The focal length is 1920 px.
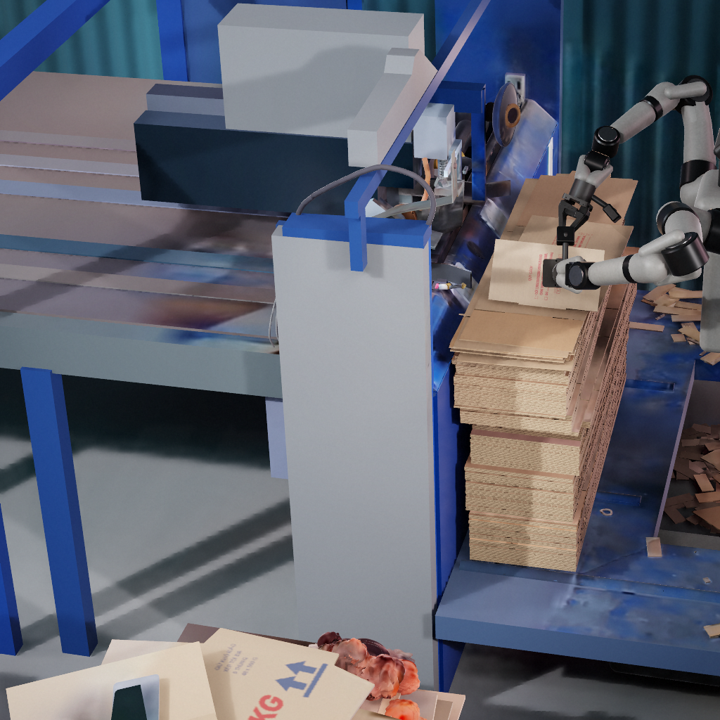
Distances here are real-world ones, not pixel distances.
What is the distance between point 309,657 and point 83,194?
6.022ft

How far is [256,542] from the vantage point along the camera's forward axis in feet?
18.429

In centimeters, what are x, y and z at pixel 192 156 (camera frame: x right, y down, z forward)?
(-43.5, -52.8, 497.9)

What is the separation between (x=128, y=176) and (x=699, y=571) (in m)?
1.943

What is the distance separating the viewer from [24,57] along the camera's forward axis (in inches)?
192.20

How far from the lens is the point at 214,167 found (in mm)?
4978

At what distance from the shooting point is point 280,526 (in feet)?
18.646

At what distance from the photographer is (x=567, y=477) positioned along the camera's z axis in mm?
4697

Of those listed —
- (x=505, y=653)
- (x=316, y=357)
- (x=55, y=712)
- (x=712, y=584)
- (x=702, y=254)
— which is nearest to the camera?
(x=55, y=712)

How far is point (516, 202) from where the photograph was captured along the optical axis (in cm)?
519.0

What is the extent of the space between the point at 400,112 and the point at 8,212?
53.23 inches

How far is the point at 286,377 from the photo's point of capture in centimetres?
449.6

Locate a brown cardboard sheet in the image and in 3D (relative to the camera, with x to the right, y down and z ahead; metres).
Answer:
(548,330), at (0.448, -0.071, 4.565)

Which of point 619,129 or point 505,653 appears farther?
point 505,653

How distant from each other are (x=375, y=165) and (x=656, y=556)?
4.391ft

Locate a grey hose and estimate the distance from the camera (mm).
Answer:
(389, 167), 4224 mm

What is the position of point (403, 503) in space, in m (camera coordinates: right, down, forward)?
(0.105, 0.342, 4.588)

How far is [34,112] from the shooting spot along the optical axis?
19.293ft

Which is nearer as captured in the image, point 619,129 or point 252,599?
point 619,129
